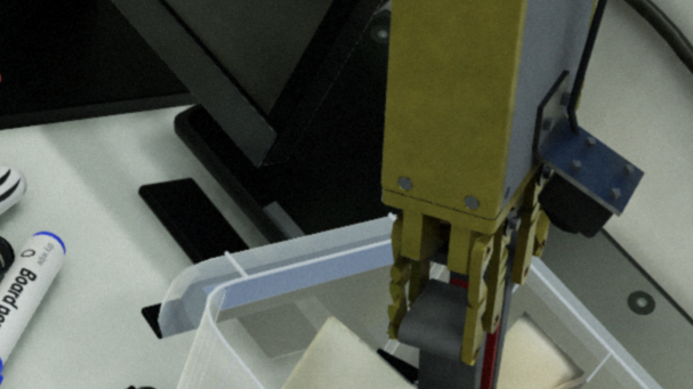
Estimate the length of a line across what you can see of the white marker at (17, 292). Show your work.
Actual size ≈ 1.8 cm
Opposite edges: (0, 282), (38, 305)
Size in the image = √((38 - 0)² + (305 - 282)²) = 44 px
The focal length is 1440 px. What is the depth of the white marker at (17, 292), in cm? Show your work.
Distance from the camera = focal length × actual size / size in the image = 1440 × 1.8 / 44 = 58.9 cm
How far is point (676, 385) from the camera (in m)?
0.646
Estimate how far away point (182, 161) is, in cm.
73.1
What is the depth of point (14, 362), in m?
0.587
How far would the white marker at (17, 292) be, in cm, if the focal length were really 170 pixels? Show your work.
Distance from the camera = focal length × actual size / size in the image = 170 × 1.8 / 44 = 7.0 cm
